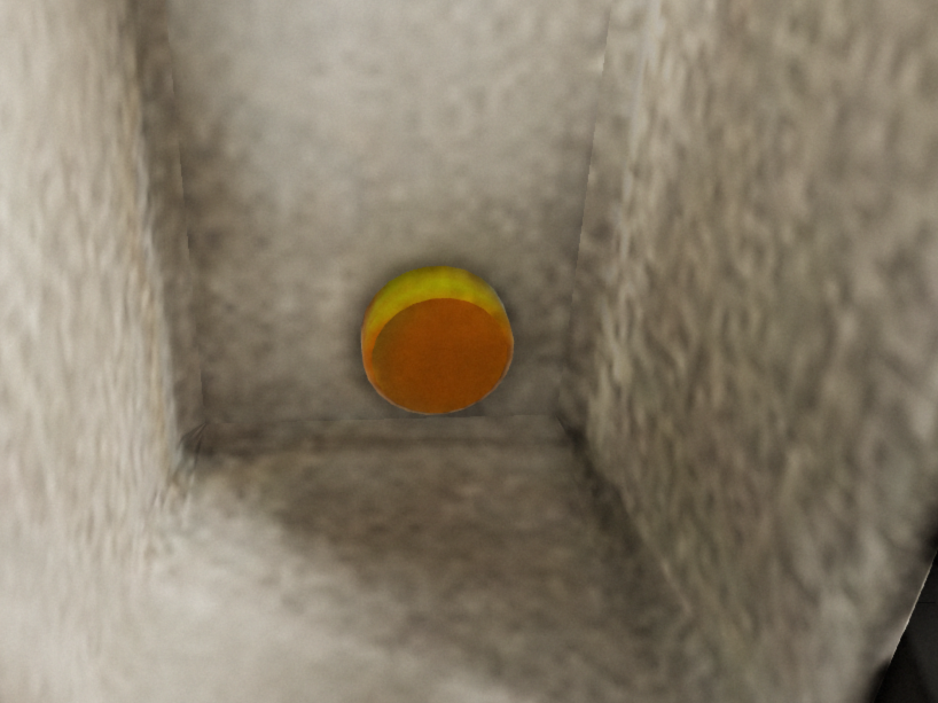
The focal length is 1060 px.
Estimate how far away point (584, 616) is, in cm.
11.8
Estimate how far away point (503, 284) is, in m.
0.13
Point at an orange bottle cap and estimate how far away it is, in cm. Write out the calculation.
Pixel: (464, 340)
Opposite edges: (362, 358), (509, 322)
Apparent size = √((509 - 362)² + (358 - 322)²) = 151 px
True size ≈ 1.8 cm
Distance = focal length · true size / apparent size = 1060 · 1.8 / 151 = 12.6 cm
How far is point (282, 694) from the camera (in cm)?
11.1
